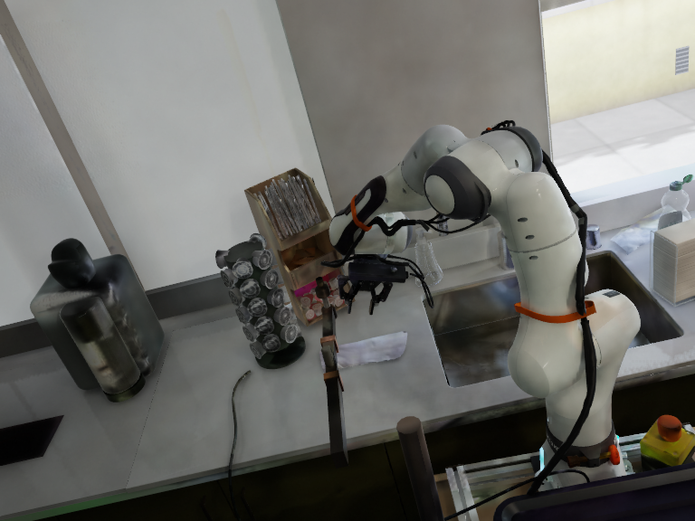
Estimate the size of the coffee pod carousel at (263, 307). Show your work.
Actual size ≈ 36.0 cm
Edge pixels: (239, 243), (285, 366)
Apparent size = √((285 - 239)² + (366 - 243)²) = 131 px
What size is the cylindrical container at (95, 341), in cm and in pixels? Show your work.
Actual size ≈ 28.4 cm
Edge pixels: (76, 301), (125, 389)
Apparent size = √((125 - 76)² + (389 - 301)²) = 101 px
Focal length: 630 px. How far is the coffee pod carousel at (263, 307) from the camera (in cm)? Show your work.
Depth = focal length · actual size / apparent size = 630 · 36.0 / 131 = 173.1 cm
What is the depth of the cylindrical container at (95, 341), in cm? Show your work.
Depth = focal length · actual size / apparent size = 630 · 28.4 / 101 = 177.1 cm
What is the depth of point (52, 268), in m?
1.647
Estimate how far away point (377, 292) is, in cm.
191.1
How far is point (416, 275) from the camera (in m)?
1.484
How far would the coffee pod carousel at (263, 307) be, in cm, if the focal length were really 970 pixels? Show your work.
Depth = focal length · actual size / apparent size = 970 · 36.0 / 131 = 266.6 cm
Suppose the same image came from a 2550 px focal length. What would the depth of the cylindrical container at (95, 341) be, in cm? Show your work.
Depth = focal length · actual size / apparent size = 2550 · 28.4 / 101 = 717.0 cm
